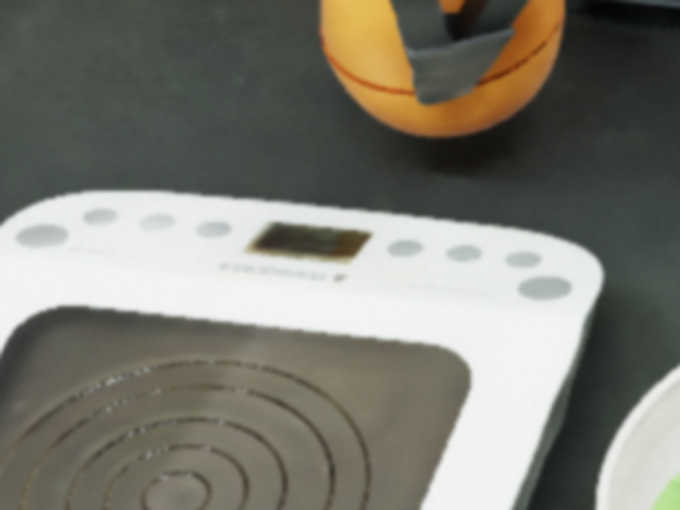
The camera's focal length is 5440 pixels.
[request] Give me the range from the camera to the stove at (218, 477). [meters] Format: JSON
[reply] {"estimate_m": 1.23}
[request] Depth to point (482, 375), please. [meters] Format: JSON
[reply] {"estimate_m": 1.24}
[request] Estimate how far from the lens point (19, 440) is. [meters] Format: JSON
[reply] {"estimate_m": 1.25}
